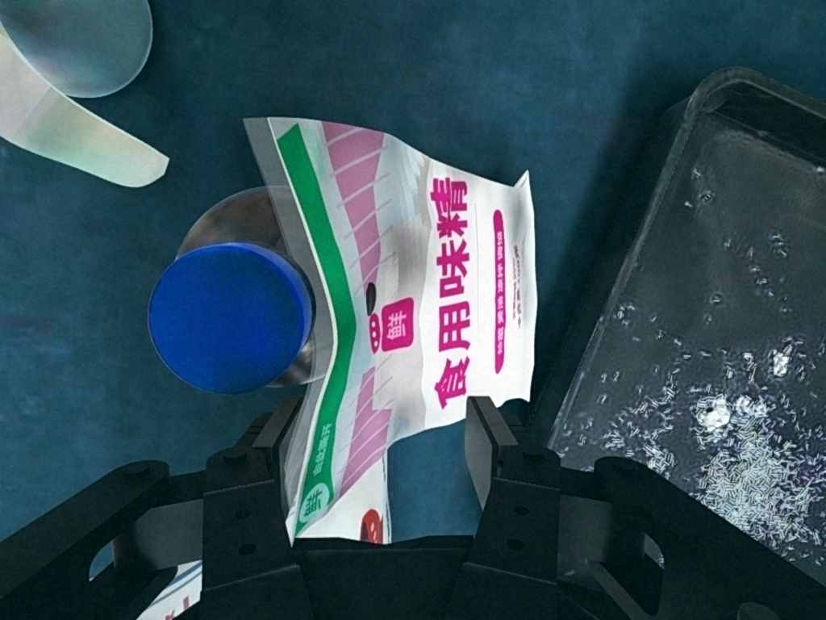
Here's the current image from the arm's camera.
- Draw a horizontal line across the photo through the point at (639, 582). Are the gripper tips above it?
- Yes.
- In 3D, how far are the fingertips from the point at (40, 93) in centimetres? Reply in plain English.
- About 14.0cm.
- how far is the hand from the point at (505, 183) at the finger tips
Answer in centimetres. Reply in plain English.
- That's about 14.8cm.
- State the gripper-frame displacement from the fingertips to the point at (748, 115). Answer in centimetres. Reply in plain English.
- 17.2cm right, 11.4cm up and 9.3cm forward from the fingertips.
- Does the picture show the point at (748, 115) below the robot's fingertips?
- No.
